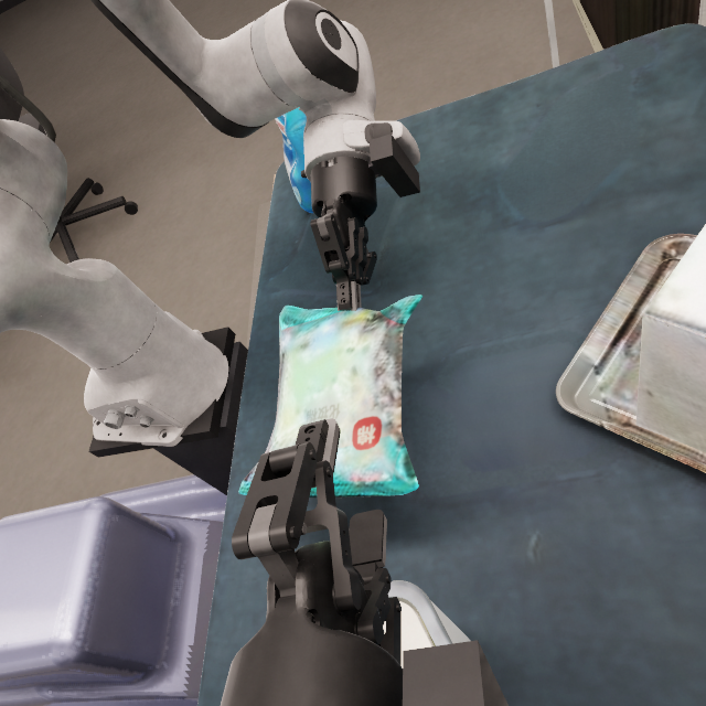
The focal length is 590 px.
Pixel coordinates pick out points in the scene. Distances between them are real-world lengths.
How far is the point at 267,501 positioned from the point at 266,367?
0.580m

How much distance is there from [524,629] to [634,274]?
39.3 cm

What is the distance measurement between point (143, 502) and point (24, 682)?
497mm

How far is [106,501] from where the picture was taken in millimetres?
786

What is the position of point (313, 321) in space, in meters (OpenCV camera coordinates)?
(-0.043, -0.034, 0.646)

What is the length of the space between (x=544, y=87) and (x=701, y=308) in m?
0.621

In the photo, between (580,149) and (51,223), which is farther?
(580,149)

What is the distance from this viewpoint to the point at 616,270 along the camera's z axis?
2.281ft

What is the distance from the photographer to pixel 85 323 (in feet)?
2.120

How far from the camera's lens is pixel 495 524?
0.591 metres

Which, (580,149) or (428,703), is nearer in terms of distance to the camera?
(428,703)

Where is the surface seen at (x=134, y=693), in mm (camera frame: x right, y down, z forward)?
(-286, 445, 774)

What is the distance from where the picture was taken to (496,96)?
3.123 ft

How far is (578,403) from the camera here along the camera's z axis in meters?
0.624

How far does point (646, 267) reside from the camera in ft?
2.191

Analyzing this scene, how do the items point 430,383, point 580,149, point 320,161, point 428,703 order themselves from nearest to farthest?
point 428,703 → point 320,161 → point 430,383 → point 580,149

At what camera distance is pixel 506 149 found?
87.7 cm

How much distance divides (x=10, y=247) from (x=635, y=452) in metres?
0.621

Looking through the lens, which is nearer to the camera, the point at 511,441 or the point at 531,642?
the point at 531,642

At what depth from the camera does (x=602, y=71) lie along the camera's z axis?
889 mm

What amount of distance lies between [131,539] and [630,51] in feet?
3.310

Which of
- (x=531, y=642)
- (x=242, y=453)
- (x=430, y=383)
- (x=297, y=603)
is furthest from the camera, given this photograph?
(x=242, y=453)

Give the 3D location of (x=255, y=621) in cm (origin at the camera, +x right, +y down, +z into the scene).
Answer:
(-10.4, 28.7, 63.2)
